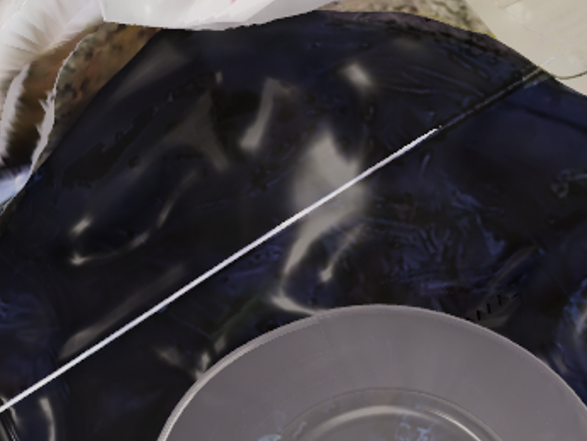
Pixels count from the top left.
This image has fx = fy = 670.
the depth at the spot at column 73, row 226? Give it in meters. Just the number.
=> 0.300
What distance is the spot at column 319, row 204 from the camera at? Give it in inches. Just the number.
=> 11.4
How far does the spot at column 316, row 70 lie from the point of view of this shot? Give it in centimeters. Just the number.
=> 30.4
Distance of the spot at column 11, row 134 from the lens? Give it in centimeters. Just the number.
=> 27.6
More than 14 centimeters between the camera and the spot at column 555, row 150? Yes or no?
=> yes
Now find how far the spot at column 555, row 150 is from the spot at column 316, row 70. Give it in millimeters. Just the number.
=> 115
